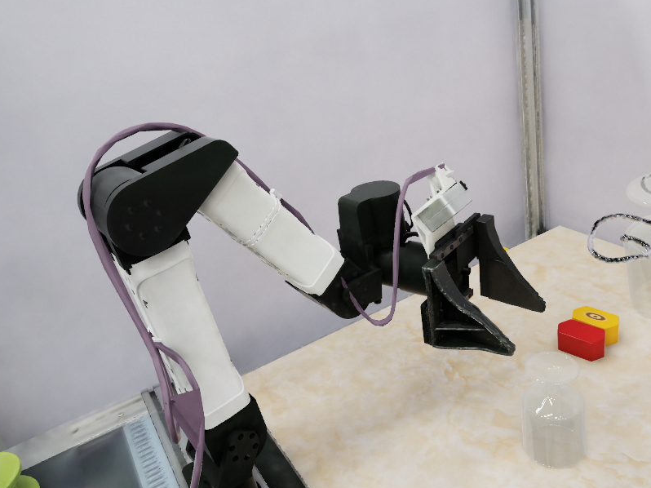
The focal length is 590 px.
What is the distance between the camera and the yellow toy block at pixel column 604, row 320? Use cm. 81 centimetres
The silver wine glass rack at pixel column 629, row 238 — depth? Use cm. 40 centimetres
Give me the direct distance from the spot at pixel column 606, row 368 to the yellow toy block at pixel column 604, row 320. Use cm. 7 centimetres
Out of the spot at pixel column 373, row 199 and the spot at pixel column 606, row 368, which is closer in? The spot at pixel column 373, row 199
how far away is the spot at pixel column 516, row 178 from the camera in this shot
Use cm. 117 centimetres
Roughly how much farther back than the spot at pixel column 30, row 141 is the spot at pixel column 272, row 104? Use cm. 13 centimetres
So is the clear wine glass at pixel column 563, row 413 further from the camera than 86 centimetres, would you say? No
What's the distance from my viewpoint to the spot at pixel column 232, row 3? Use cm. 82 centimetres
